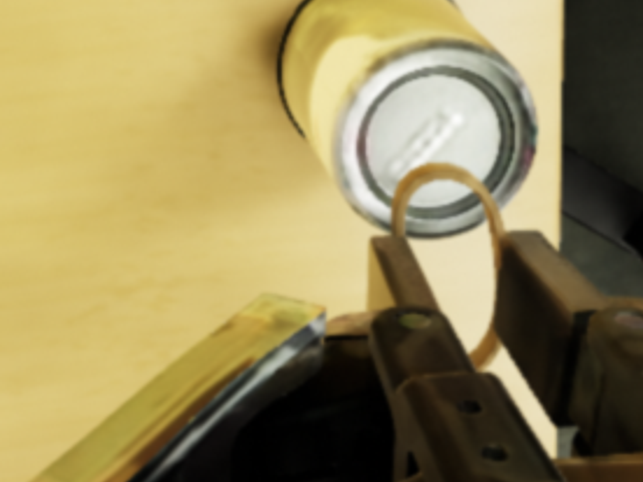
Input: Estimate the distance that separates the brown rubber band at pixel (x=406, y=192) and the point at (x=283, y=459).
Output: 6.3cm
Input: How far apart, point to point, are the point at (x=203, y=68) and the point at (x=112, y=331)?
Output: 10.3cm
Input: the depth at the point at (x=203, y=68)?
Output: 28.4cm
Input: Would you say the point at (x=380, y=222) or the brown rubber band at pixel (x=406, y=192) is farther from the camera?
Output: the point at (x=380, y=222)
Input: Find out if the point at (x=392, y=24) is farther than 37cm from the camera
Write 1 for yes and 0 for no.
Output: 0
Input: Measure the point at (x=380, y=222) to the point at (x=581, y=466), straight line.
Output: 11.9cm
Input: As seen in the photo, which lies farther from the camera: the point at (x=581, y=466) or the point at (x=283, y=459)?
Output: the point at (x=283, y=459)
